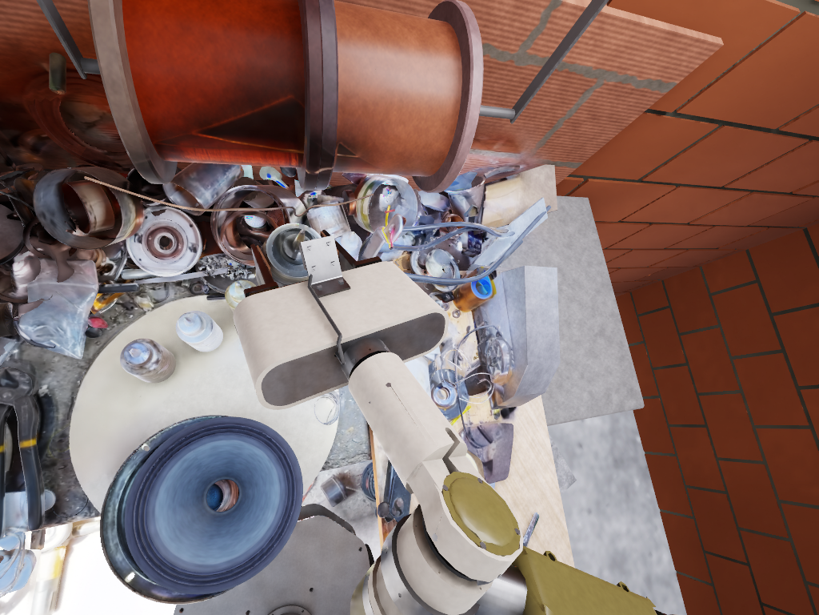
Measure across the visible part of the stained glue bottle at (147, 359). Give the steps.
Actual size ≈ 5.7 cm
Edge pixels: (138, 378), (157, 342)
Size in pixels = √((157 - 138)² + (378 - 342)²) = 41 px
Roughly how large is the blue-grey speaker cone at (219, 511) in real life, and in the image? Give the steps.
Actual size ≈ 20.0 cm
Edge pixels: (156, 448), (270, 562)
Size in pixels = √((270 - 156)² + (562 - 448)²) = 161 px
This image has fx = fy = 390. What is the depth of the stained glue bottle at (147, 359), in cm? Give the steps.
Depth = focal length × actual size / size in pixels = 390 × 5.7 / 41 = 54.2 cm
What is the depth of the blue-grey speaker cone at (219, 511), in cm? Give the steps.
Depth = focal length × actual size / size in pixels = 390 × 20.0 / 161 = 48.4 cm
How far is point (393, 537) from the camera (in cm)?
20.8
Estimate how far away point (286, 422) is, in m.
0.615
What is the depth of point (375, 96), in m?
0.356
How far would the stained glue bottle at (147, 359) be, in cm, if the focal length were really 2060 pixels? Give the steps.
Depth = focal length × actual size / size in pixels = 2060 × 5.7 / 41 = 286.4 cm
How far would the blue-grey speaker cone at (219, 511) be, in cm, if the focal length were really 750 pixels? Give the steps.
Depth = focal length × actual size / size in pixels = 750 × 20.0 / 161 = 93.2 cm
